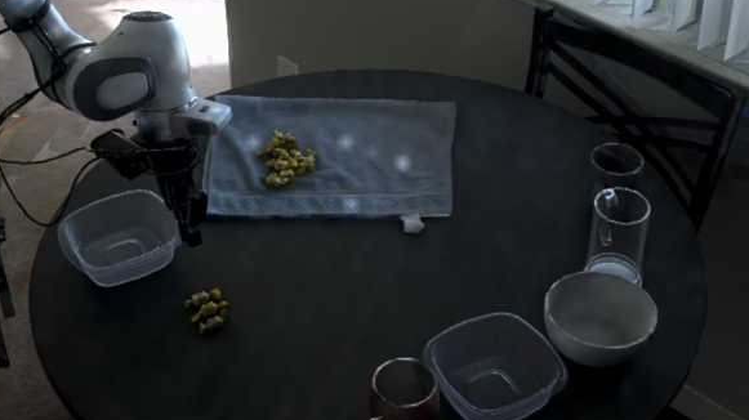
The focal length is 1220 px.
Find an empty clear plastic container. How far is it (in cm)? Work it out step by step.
Pixel: (480, 367)
Endpoints: (469, 319), (525, 417)
Apparent size = √((525 − 469)² + (417 − 319)²) = 113 px
Physical size ≈ 16.5 cm
Distance from the camera = focal length × physical size ÷ apparent size = 1220 × 16.5 ÷ 113 = 178.1 cm
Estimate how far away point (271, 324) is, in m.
1.816
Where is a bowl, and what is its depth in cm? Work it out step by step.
Pixel: (598, 317)
Endpoints: (544, 319), (657, 319)
Apparent size = 657 − 544 = 113 px
Physical size ≈ 16.3 cm
Distance from the camera = focal length × physical size ÷ apparent size = 1220 × 16.3 ÷ 113 = 176.0 cm
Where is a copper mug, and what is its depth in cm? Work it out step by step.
Pixel: (396, 397)
Endpoints: (368, 403), (439, 407)
Apparent size = √((439 − 368)² + (407 − 403)²) = 71 px
Physical size ≈ 9.3 cm
Distance from the camera = focal length × physical size ÷ apparent size = 1220 × 9.3 ÷ 71 = 159.8 cm
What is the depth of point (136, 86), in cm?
165.3
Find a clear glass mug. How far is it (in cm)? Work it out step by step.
Pixel: (627, 237)
Endpoints: (590, 229), (645, 239)
Apparent size = √((645 − 590)² + (239 − 229)²) = 56 px
Physical size ≈ 8.4 cm
Distance from the camera = focal length × physical size ÷ apparent size = 1220 × 8.4 ÷ 56 = 183.0 cm
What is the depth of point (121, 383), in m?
1.704
